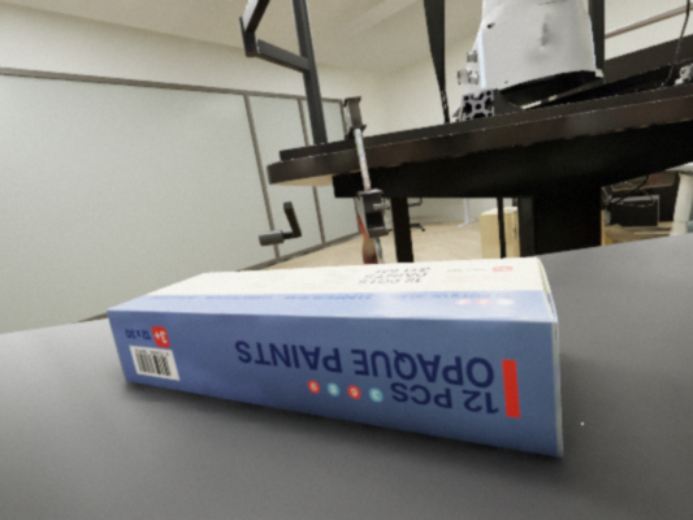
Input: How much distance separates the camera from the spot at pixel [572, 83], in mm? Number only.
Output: 485
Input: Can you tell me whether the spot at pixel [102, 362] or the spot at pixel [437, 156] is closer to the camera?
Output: spot at pixel [102, 362]
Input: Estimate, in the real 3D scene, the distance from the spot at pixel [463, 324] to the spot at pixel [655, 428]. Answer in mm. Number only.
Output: 69
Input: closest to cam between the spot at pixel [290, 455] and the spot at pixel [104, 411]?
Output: spot at pixel [290, 455]
